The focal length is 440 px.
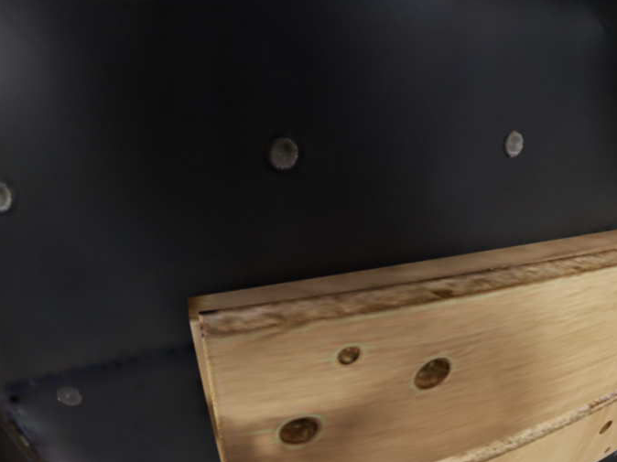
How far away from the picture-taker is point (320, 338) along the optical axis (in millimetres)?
123

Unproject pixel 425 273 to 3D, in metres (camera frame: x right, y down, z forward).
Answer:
(0.039, 0.014, 0.145)

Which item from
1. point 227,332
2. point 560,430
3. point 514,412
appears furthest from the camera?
point 560,430

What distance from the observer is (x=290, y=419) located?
0.438ft

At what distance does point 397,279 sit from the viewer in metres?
0.14

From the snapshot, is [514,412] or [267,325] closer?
[267,325]

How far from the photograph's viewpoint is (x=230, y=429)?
5.06 inches

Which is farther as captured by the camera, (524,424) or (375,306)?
(524,424)

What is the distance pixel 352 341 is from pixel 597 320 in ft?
0.40

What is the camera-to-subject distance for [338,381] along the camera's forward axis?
0.13 meters

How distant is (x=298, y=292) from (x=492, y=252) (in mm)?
77

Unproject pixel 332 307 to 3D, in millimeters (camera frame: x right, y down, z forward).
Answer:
(7, 22, 125)

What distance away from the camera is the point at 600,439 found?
263mm

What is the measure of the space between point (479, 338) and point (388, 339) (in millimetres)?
37

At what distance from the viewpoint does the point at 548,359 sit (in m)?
0.16

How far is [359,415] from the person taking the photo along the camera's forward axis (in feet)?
0.47

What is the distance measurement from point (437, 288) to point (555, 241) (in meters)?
0.07
